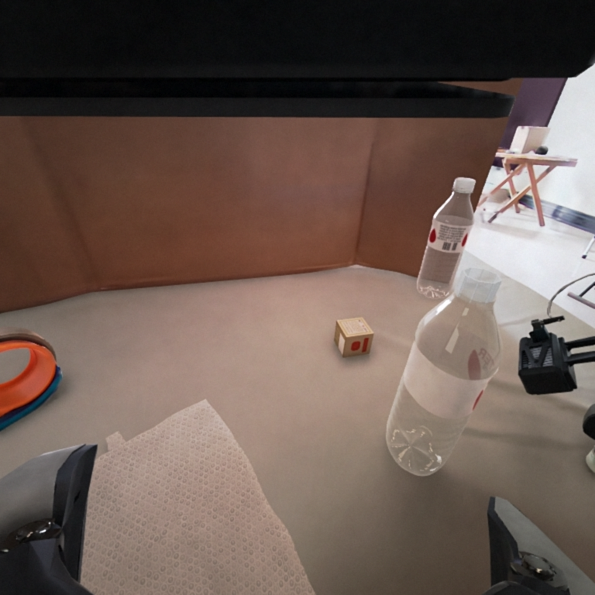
<question>When you look at this photo, can you tell me which of the two, the small tan cube box located at (x=347, y=331) or pixel (x=324, y=58), is positioned farther away from the camera that took it?</question>
<answer>the small tan cube box located at (x=347, y=331)</answer>
<question>How far is the orange tape dispenser located at (x=16, y=401) from me, looking through this camera, in cm?</question>
<answer>around 34.8 cm</answer>
<question>Compared with the clear water bottle located at (x=451, y=394), is pixel (x=85, y=259) farther from the camera? Answer yes or no.</question>
<answer>yes</answer>
<question>Estimate the distance that separates the orange tape dispenser located at (x=16, y=401) and the small tan cube box located at (x=347, y=331). (in cm)</question>
<answer>around 42.3 cm</answer>
<question>I'd like the distance from the camera to pixel (x=325, y=162). (in cm)</question>
<answer>around 57.0 cm</answer>
<question>What's the distance from my viewpoint to pixel (x=147, y=135), in cm?</question>
<answer>around 47.8 cm</answer>
<question>Looking at this photo, what's the depth of pixel (x=61, y=181), in cm?</question>
<answer>around 48.2 cm</answer>
<question>Camera distance of pixel (x=422, y=401), in cm?</question>
<answer>around 25.5 cm</answer>
